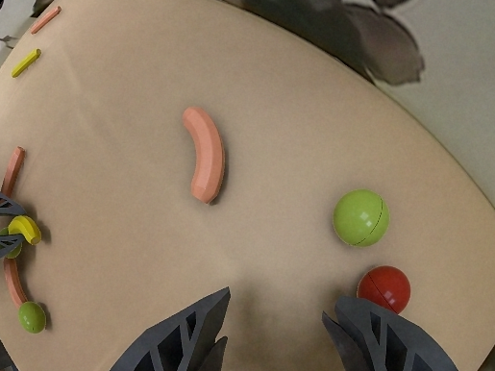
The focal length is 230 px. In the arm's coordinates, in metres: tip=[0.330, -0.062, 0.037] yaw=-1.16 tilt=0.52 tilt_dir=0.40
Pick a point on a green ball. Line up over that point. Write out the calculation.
Green ball: pixel (353, 217)
Spot straight below the gripper: (279, 277)
Gap right in the picture ≈ 0.038 m
Gap up in the picture ≈ 0.037 m
Picture right, in the arm's axes = (cos(yaw), sin(yaw)) = (cos(-1.16), sin(-1.16)) = (0.399, -0.917)
Picture up, in the arm's axes = (-sin(yaw), cos(yaw)) = (0.917, 0.399)
Move = gap right × picture right + gap up × picture up = 0.038 × (0.399, -0.917) + 0.037 × (0.917, 0.399) = (0.049, -0.020) m
Target = tip + move = (0.330, -0.062) + (0.049, -0.020) = (0.379, -0.082) m
Distance to move = √(0.049² + (-0.020)²) = 0.053 m
Already lined up (within 0.02 m)? 0.053 ≥ 0.02, so no
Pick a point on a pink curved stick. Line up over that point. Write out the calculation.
Pink curved stick: pixel (208, 191)
Spot straight below the gripper: (279, 277)
Gap right in the picture ≈ -0.042 m
Gap up in the picture ≈ 0.053 m
Picture right, in the arm's axes = (cos(yaw), sin(yaw)) = (cos(-1.16), sin(-1.16)) = (0.399, -0.917)
Picture up, in the arm's axes = (-sin(yaw), cos(yaw)) = (0.917, 0.399)
Move = gap right × picture right + gap up × picture up = -0.042 × (0.399, -0.917) + 0.053 × (0.917, 0.399) = (0.032, 0.060) m
Target = tip + move = (0.330, -0.062) + (0.032, 0.060) = (0.362, -0.002) m
Distance to move = √(0.032² + 0.060²) = 0.068 m
Already lined up (within 0.02 m)? 0.068 ≥ 0.02, so no
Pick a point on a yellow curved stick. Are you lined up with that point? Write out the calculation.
Yellow curved stick: pixel (27, 228)
Spot straight below the gripper: (279, 277)
Gap right in the picture ≈ -0.225 m
Gap up in the picture ≈ 0.019 m
Picture right, in the arm's axes = (cos(yaw), sin(yaw)) = (cos(-1.16), sin(-1.16)) = (0.399, -0.917)
Picture up, in the arm's axes = (-sin(yaw), cos(yaw)) = (0.917, 0.399)
Move = gap right × picture right + gap up × picture up = -0.225 × (0.399, -0.917) + 0.019 × (0.917, 0.399) = (-0.072, 0.214) m
Target = tip + move = (0.330, -0.062) + (-0.072, 0.214) = (0.258, 0.152) m
Distance to move = √((-0.072)² + 0.214²) = 0.226 m
Lined up (within 0.02 m)? 0.226 ≥ 0.02, so no
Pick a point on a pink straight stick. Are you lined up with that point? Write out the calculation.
Pink straight stick: pixel (17, 160)
Spot straight below the gripper: (279, 277)
Gap right in the picture ≈ -0.300 m
Gap up in the picture ≈ 0.090 m
Picture right, in the arm's axes = (cos(yaw), sin(yaw)) = (cos(-1.16), sin(-1.16)) = (0.399, -0.917)
Picture up, in the arm's axes = (-sin(yaw), cos(yaw)) = (0.917, 0.399)
Move = gap right × picture right + gap up × picture up = -0.300 × (0.399, -0.917) + 0.090 × (0.917, 0.399) = (-0.037, 0.311) m
Target = tip + move = (0.330, -0.062) + (-0.037, 0.311) = (0.293, 0.249) m
Distance to move = √((-0.037)² + 0.311²) = 0.313 m
Lined up (within 0.02 m)? 0.313 ≥ 0.02, so no
